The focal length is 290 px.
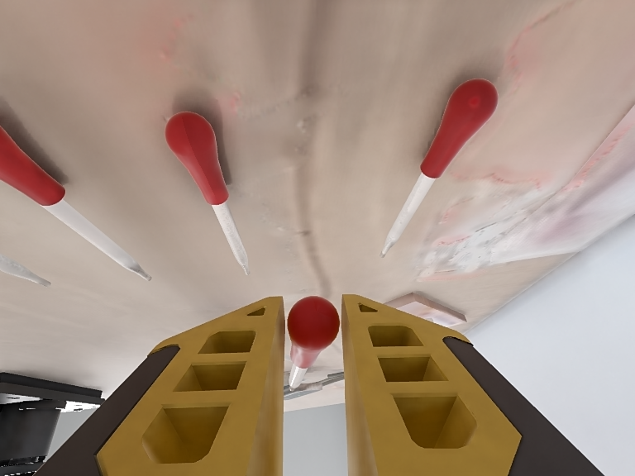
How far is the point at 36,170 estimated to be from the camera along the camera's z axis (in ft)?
0.339

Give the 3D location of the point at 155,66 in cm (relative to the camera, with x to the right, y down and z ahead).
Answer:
(-4.8, -5.1, 8.7)

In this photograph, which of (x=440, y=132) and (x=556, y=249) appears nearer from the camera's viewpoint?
(x=440, y=132)

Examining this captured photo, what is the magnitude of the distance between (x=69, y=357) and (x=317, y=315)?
1.175 feet

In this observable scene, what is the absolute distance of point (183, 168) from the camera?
0.119 meters

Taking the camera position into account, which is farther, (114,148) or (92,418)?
(114,148)

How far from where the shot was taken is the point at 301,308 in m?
0.082

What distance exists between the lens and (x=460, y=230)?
0.190 metres

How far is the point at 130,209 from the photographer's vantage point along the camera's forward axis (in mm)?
135

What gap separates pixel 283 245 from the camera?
0.177m

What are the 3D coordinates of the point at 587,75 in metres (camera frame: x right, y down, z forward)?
(0.100, -0.060, 0.108)

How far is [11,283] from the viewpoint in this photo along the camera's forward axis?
17.3cm

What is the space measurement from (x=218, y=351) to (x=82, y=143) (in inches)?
3.62

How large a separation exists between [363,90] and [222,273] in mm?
146

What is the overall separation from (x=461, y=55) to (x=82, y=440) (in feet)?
0.429

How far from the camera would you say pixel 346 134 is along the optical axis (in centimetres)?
11.6

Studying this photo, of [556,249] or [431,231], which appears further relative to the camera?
[556,249]
